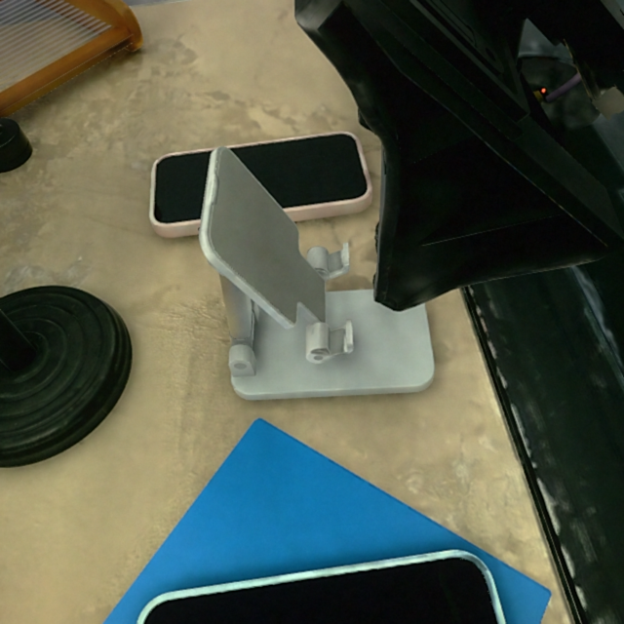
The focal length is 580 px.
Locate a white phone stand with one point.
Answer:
(266, 338)

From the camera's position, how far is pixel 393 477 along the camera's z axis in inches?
11.46

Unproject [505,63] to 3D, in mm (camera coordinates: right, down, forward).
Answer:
(42, -53, 126)

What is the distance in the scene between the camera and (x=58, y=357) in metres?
0.33

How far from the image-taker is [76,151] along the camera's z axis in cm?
46.1

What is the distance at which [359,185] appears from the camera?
39.5 centimetres

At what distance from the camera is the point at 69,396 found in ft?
1.02

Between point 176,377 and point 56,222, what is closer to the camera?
point 176,377

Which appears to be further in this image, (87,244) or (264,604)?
(87,244)

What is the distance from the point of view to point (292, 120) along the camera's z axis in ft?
1.51

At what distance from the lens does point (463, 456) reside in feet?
0.97

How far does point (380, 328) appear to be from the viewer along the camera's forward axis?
1.089ft

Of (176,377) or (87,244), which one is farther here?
(87,244)

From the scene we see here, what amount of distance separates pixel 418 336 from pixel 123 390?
0.554 feet

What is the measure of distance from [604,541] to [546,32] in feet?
0.70

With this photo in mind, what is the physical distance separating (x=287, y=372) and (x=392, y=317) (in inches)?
2.71

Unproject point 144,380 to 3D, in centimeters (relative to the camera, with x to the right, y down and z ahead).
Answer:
(-9.6, 3.9, 33.5)

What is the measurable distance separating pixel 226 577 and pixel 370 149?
30.5cm
